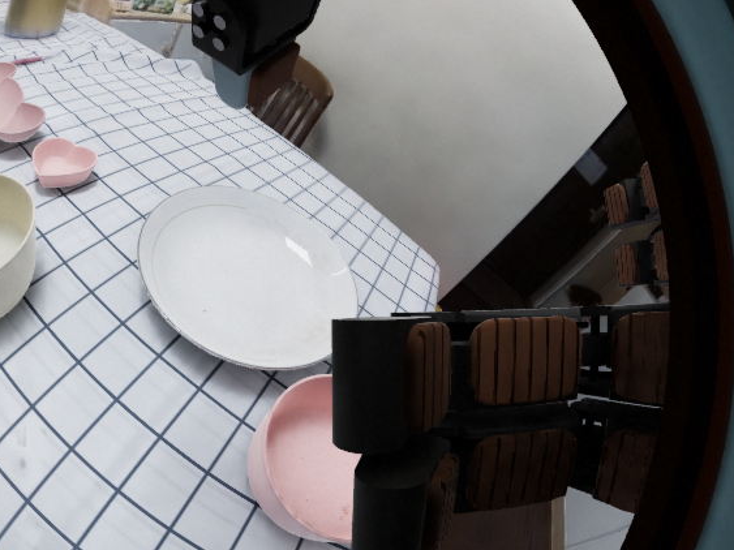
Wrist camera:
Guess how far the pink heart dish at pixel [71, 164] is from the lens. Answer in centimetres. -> 24.3cm
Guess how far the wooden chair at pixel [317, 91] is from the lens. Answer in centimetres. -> 97.6cm
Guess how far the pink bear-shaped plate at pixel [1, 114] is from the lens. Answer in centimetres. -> 20.4cm
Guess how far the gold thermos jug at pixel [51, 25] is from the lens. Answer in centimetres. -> 33.8cm
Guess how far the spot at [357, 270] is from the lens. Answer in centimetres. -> 41.3cm
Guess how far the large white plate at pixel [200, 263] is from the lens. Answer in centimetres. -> 27.2cm
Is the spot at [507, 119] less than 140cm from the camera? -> yes
